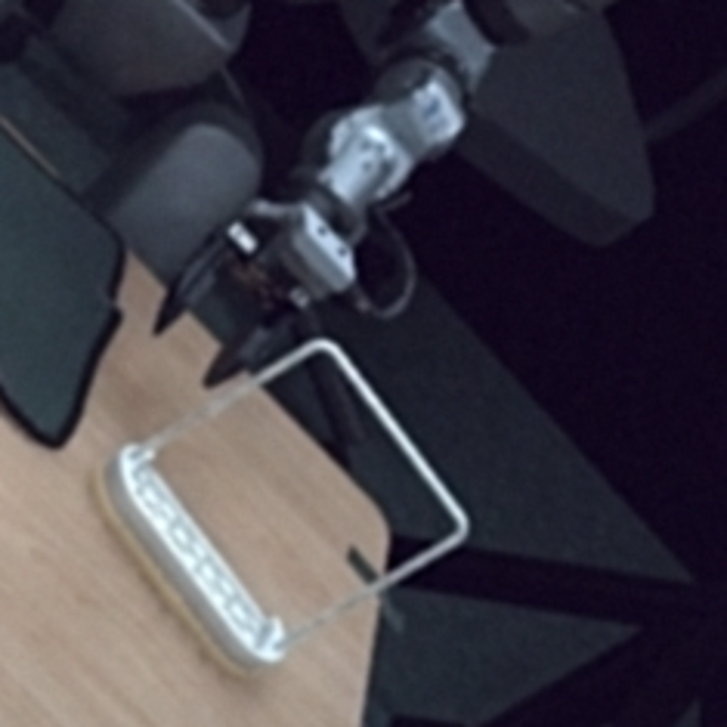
<question>please estimate depth for the small white rack at (156, 511)
Give it in meters. Roughly is fine. Answer in JSON.</question>
<answer>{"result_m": 2.2}</answer>
<question>Edge to edge, how wide is the small white rack at (156, 511)? Give it in meters. Roughly is fine. Answer in JSON.</question>
<answer>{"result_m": 0.2}</answer>
